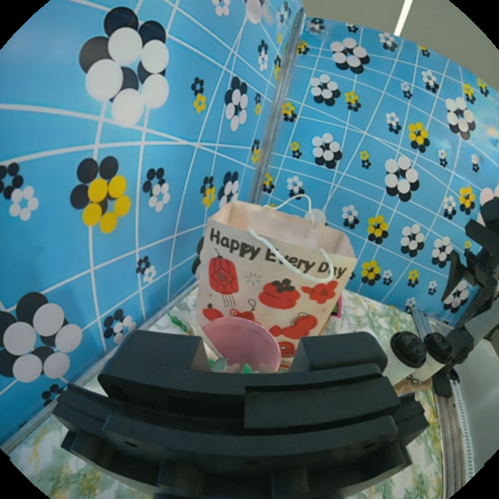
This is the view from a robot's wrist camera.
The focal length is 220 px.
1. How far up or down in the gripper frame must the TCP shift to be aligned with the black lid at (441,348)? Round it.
Down by 0.16 meters
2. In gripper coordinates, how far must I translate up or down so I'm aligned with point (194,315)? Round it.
Down by 0.17 meters
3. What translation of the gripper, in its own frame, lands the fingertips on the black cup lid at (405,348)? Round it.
Right by 0.27 meters, down by 0.13 meters, forward by 0.11 meters
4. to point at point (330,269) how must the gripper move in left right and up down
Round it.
Right by 0.08 meters, up by 0.04 meters
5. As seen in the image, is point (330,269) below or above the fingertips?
Above
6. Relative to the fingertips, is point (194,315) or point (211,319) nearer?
Point (211,319)
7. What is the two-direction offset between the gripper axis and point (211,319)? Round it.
Left by 0.07 meters, down by 0.10 meters
